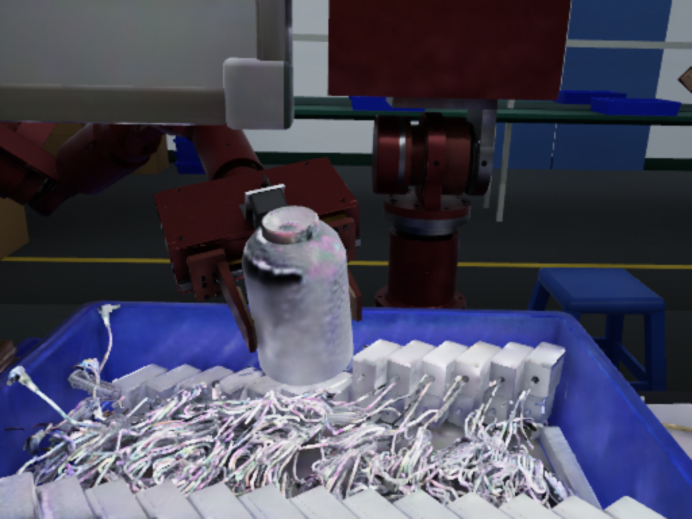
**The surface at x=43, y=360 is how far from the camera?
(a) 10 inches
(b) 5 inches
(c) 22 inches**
(c) 22 inches

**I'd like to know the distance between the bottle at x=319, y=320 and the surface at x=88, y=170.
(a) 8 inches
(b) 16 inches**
(b) 16 inches

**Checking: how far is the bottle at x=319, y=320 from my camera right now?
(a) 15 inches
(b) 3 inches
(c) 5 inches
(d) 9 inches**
(a) 15 inches

